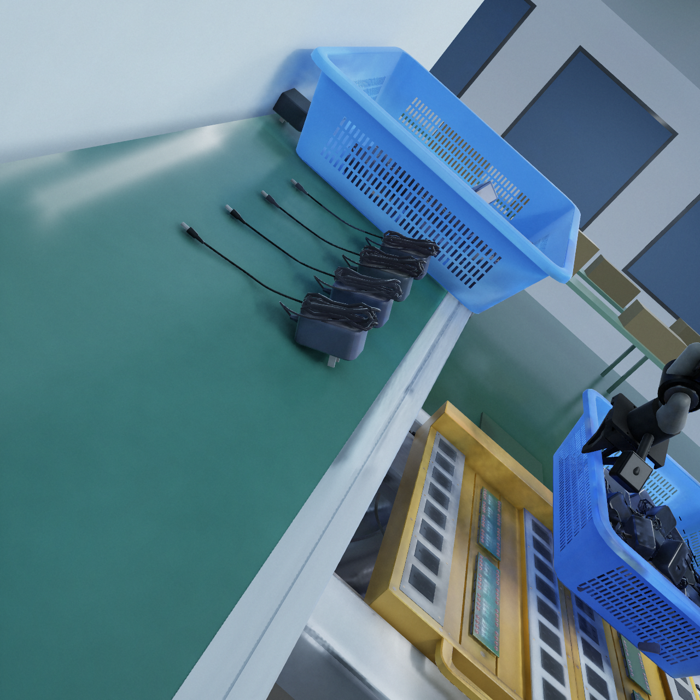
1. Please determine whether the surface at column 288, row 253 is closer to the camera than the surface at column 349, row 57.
yes
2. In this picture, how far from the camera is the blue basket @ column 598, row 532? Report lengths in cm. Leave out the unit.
95.9
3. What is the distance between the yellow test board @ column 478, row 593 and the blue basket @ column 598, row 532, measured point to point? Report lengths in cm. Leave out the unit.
17.8
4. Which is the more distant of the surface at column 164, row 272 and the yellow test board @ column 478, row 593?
yellow test board @ column 478, row 593
